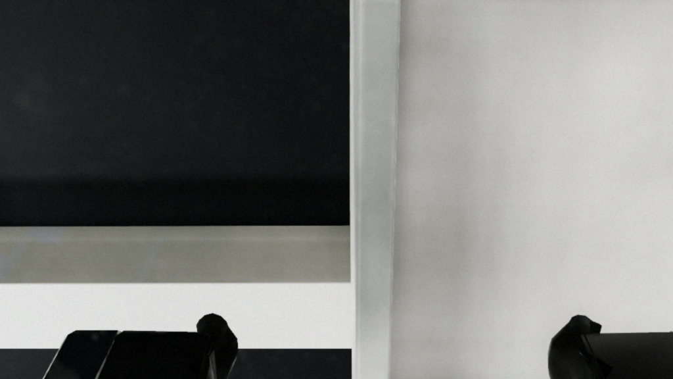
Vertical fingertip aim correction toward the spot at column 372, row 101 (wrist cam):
up
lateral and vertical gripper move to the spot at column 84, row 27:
2.7 inches to the left / 0.3 inches up
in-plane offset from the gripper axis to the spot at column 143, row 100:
2.2 inches to the left / 0.5 inches down
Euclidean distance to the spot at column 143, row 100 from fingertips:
5.5 inches
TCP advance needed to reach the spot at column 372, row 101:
0.2 inches
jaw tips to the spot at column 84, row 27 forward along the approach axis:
5.0 inches
